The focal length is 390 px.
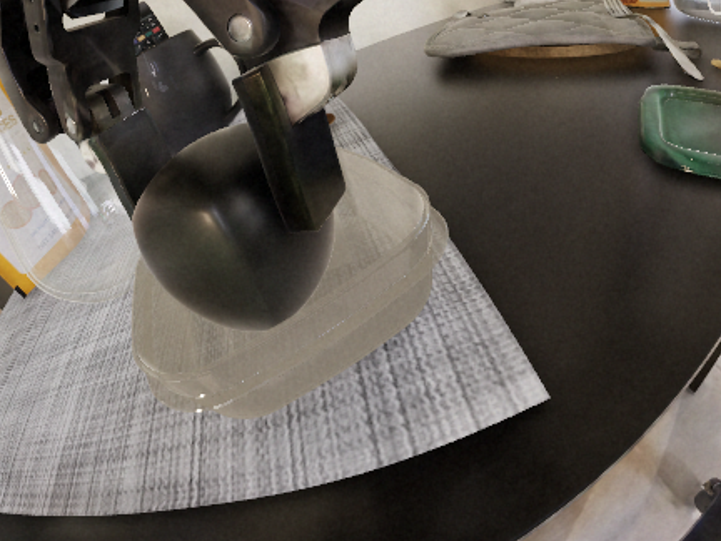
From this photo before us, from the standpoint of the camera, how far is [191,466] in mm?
93

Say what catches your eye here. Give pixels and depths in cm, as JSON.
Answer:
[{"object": "silver fork", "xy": [688, 65], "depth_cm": 17.0}, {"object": "grey pot holder", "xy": [578, 29], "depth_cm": 23.1}]

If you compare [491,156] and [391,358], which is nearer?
[391,358]

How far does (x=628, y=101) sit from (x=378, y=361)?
0.660 ft

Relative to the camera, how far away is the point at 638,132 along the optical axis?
0.474 feet

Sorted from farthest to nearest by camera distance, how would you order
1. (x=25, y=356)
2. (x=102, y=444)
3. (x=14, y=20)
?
(x=25, y=356) → (x=102, y=444) → (x=14, y=20)

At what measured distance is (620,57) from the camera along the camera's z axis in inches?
8.63

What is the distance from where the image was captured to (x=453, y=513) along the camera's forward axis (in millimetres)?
71

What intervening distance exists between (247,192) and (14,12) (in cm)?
10.3

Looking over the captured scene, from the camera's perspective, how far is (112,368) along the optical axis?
0.134 m

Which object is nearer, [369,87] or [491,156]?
[491,156]

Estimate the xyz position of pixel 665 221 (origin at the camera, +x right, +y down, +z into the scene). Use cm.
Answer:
(10.8, -1.5, 10.7)

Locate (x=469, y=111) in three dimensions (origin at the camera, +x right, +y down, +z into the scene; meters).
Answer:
(0.067, -0.093, 0.212)

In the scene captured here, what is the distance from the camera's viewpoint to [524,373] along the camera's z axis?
0.088 meters

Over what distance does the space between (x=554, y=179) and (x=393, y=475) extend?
4.91 inches

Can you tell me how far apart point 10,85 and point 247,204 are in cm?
9.8

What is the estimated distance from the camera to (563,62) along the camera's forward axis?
0.773 feet

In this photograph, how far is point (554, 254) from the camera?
115 mm
